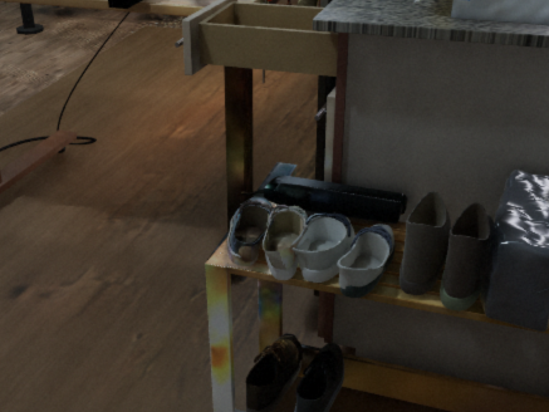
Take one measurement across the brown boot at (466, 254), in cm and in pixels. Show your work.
Real size ≈ 18.5 cm
Edges: (457, 309), (476, 202)
Apparent size = √((476 - 457)² + (309 - 202)²) = 109 px
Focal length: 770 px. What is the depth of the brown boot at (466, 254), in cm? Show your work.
Distance = focal length × real size / apparent size = 770 × 18.5 / 109 = 130.7 cm
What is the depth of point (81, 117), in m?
3.315
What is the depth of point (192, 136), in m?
3.097
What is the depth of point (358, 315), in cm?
173.1
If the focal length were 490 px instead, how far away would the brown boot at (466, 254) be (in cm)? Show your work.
Distance = focal length × real size / apparent size = 490 × 18.5 / 109 = 83.2 cm
